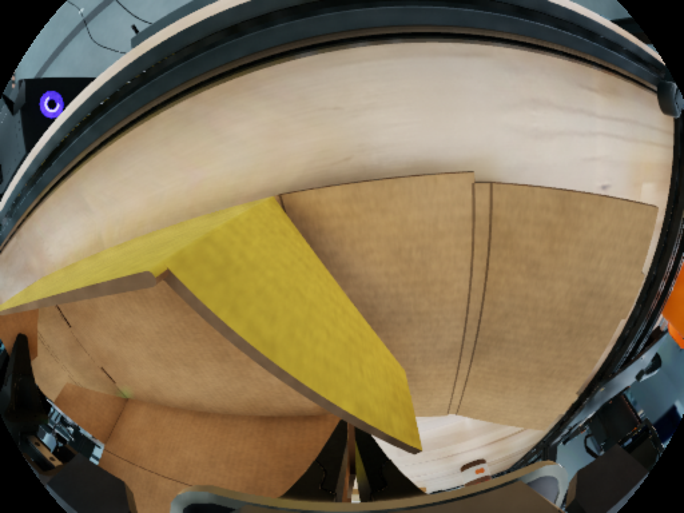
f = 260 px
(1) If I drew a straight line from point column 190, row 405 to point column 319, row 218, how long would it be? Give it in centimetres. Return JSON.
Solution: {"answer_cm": 19.7}
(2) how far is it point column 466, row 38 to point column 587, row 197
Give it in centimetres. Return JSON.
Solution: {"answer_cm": 6.7}
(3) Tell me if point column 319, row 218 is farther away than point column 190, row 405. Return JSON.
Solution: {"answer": false}
